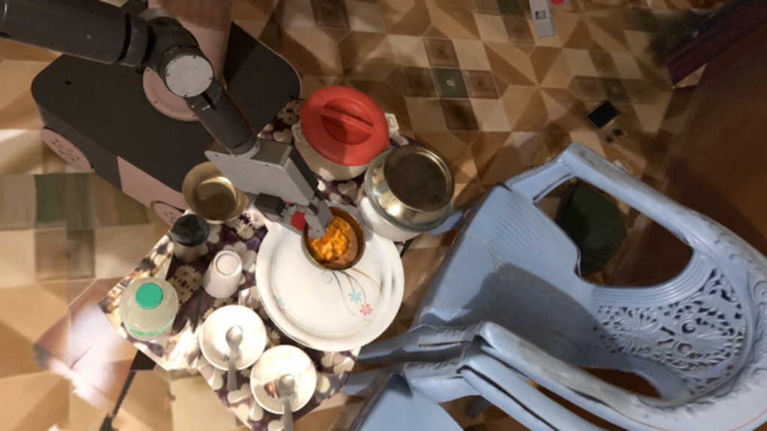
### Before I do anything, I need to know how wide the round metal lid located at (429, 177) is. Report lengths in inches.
~5.9 inches

